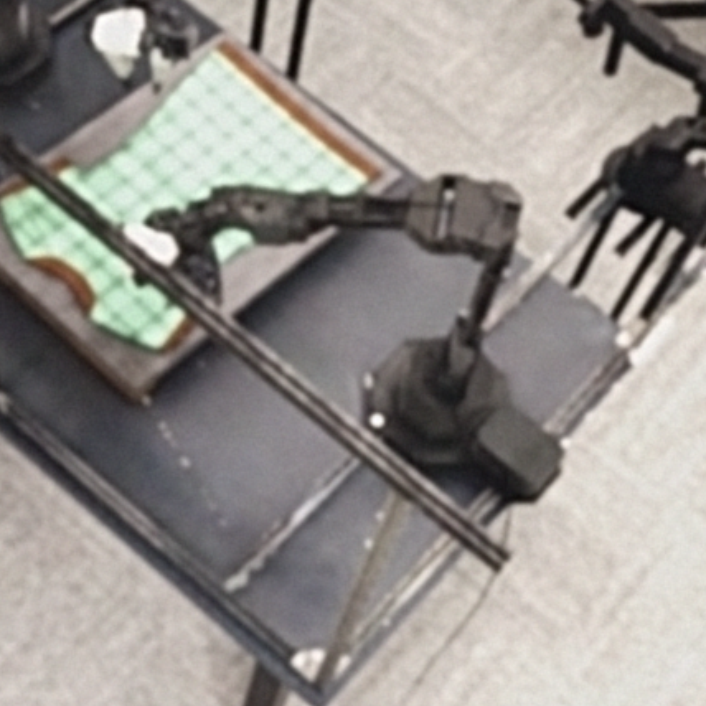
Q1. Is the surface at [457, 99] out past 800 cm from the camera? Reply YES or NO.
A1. NO

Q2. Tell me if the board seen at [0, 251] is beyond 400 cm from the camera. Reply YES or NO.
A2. NO

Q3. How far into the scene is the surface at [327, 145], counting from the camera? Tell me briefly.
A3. Estimated at 221 cm.

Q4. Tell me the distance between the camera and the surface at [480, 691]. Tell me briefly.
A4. The depth is 266 cm.

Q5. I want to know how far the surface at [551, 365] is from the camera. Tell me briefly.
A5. 217 cm from the camera.

